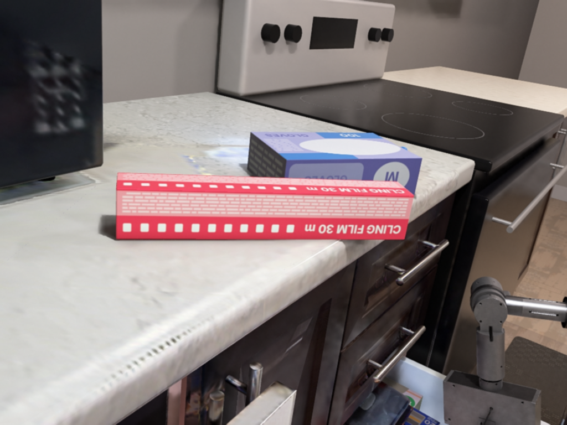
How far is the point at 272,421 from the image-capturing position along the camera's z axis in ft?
1.344

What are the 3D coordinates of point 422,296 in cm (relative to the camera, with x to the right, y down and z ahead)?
(26.1, 15.8, 103.3)

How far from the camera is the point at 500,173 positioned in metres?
1.171

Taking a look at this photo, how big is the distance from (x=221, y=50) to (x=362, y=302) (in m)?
0.722

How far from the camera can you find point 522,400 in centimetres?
87.3

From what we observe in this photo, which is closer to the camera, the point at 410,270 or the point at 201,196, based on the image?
the point at 201,196

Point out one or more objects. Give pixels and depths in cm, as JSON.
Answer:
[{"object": "long red wrap box", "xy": [279, 201], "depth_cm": 54.4}]

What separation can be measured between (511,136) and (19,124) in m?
0.983

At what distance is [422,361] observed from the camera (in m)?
1.134

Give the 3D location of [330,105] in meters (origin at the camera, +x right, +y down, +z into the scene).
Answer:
(0.108, -0.248, 1.273)

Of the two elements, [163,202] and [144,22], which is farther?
[144,22]

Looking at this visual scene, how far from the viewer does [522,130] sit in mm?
1252

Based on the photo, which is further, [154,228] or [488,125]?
[488,125]

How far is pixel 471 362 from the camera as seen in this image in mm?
1429

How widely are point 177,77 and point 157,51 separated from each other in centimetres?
8.1

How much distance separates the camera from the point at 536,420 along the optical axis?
2.885ft

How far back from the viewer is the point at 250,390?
19.54 inches

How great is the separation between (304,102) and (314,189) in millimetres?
746
